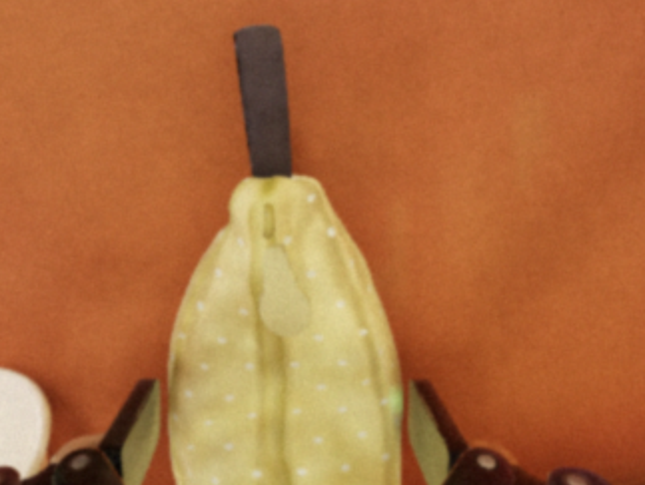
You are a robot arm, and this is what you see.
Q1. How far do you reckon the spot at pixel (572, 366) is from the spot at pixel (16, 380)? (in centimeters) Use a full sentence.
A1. The distance separating the spot at pixel (572, 366) and the spot at pixel (16, 380) is roughly 22.8 cm.

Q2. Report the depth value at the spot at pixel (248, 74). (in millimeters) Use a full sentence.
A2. From the viewpoint of this photo, the spot at pixel (248, 74) is 98 mm away.

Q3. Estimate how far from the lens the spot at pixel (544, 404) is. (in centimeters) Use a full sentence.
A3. Relative to the camera, the spot at pixel (544, 404) sits at a depth of 21.5 cm.

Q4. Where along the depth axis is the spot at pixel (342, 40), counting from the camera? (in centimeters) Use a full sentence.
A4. The z-distance from the camera to the spot at pixel (342, 40) is 14.6 cm.

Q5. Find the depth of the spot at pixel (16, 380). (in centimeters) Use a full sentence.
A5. From the viewpoint of this photo, the spot at pixel (16, 380) is 18.9 cm away.

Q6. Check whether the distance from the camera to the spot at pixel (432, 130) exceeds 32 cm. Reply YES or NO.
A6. NO.

